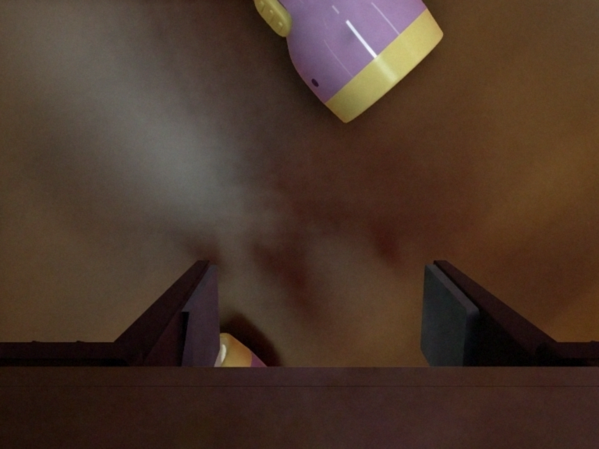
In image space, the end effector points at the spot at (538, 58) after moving up.
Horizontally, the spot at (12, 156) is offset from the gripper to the left.
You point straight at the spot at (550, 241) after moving 0.10 m to the right and 0.01 m up.
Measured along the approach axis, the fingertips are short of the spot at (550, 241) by 0.06 m.
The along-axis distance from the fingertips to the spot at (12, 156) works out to 0.04 m.
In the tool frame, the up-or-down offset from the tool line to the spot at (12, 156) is 0.04 m up.
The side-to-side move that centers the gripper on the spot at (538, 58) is 0.09 m to the right.
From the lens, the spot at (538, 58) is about 0.19 m away.
